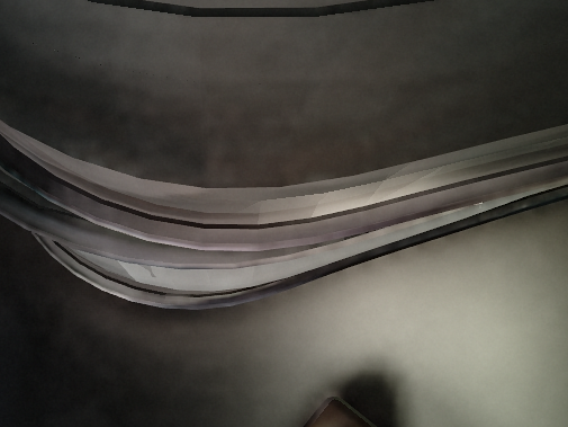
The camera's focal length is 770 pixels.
less depth (the surface at (514, 396) vs the surface at (217, 172)): the surface at (217, 172)
viewer distance to the surface at (42, 96): 60 millimetres
the surface at (433, 211) depth estimate: 95 millimetres
the surface at (540, 207) depth (from camera): 167 millimetres
camera depth of the surface at (355, 170): 71 millimetres
point-to-point distance the surface at (354, 230)–the surface at (540, 207): 86 millimetres
Euclidean distance the surface at (433, 211) to the surface at (42, 96): 52 millimetres
